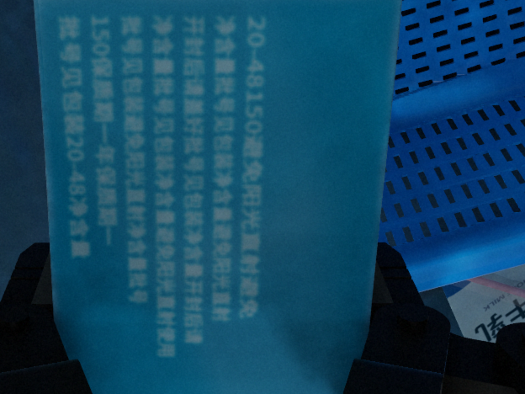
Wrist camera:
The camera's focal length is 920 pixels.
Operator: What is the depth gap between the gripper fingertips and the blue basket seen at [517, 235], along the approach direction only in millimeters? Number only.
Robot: 174
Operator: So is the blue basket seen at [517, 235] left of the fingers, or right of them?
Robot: right
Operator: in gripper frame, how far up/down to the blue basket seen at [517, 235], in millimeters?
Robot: down 76
